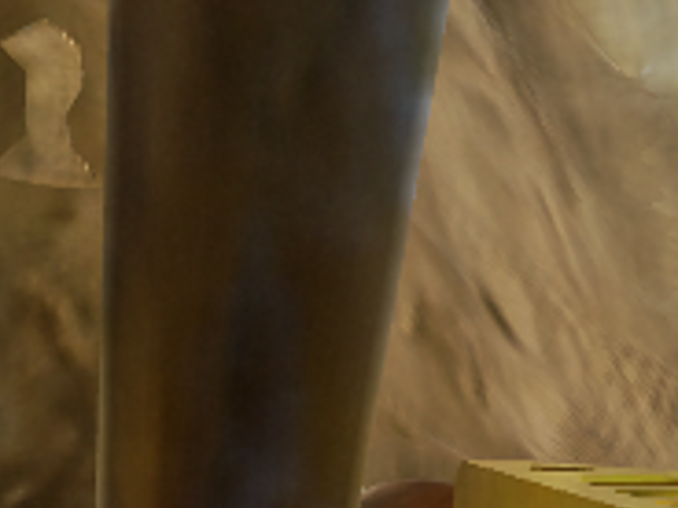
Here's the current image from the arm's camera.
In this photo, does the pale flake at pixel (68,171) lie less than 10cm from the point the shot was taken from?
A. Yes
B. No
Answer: B.
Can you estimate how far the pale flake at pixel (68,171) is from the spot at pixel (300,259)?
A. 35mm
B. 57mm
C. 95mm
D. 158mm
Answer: C.
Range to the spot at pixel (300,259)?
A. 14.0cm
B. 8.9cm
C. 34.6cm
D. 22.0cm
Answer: A.
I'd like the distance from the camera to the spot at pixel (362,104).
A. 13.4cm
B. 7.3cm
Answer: A.
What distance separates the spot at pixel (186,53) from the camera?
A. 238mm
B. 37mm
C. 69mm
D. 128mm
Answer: D.
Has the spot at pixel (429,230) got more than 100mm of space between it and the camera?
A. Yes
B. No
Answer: A.
